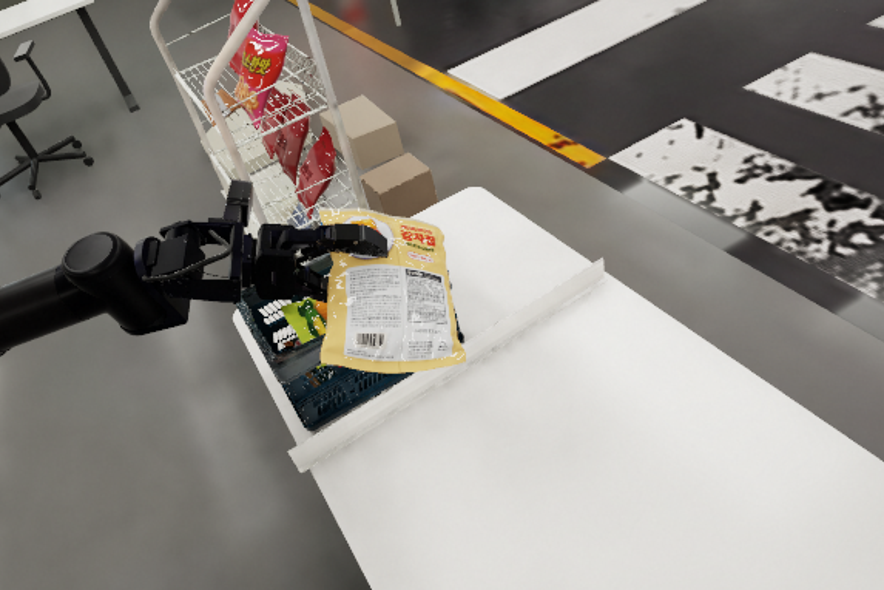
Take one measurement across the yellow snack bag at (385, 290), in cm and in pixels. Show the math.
Real span ≈ 15.6 cm
Endpoints: (327, 291), (450, 290)
Apparent span = √((450 - 327)² + (291 - 290)²) = 123 px
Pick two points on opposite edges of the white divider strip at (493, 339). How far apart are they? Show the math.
Real span ≈ 59.9 cm
Endpoints: (294, 462), (604, 271)
Apparent span = √((604 - 294)² + (462 - 271)²) = 364 px
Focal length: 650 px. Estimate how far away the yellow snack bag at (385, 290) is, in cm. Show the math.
Depth = focal length · real span / apparent span = 650 · 15.6 / 123 = 82.4 cm
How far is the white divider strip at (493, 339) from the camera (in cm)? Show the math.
Depth = focal length · real span / apparent span = 650 · 59.9 / 364 = 107.0 cm
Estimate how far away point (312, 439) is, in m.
0.961
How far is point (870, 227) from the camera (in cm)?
206.4
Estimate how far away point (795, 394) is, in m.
1.707
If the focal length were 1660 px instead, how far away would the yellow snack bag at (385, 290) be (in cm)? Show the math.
Depth = focal length · real span / apparent span = 1660 · 15.6 / 123 = 210.5 cm
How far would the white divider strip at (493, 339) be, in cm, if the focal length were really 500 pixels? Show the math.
Depth = focal length · real span / apparent span = 500 · 59.9 / 364 = 82.3 cm
